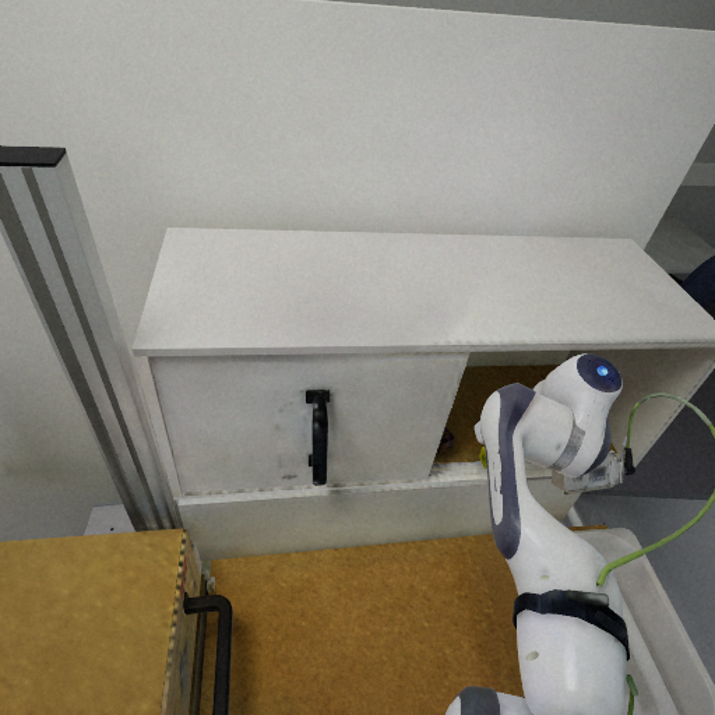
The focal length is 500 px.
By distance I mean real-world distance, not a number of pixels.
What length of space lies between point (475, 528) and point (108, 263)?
101.1 cm

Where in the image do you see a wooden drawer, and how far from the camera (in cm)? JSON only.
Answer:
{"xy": [190, 587], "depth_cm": 97.5}

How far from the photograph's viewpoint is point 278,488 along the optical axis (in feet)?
3.300

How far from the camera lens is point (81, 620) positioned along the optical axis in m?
0.830

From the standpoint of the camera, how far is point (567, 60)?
0.881m

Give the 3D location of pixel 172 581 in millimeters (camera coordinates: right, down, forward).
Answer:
(-327, 396, 887)

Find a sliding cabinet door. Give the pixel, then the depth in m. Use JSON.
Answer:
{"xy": [211, 435], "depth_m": 0.870}

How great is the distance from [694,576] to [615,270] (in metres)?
0.989

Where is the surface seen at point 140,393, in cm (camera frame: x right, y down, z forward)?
(-33.3, 5.5, 77.1)

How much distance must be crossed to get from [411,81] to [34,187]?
633 millimetres

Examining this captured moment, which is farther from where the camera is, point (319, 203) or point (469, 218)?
point (469, 218)

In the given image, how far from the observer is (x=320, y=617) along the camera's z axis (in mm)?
1060

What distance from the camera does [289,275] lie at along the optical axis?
34.76 inches

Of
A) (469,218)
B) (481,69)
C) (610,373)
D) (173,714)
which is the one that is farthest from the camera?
(469,218)

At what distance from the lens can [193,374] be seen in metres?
0.769

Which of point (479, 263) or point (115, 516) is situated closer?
point (479, 263)

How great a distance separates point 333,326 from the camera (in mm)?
792

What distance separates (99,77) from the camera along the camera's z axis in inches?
31.66

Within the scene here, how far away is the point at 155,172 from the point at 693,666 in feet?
4.541
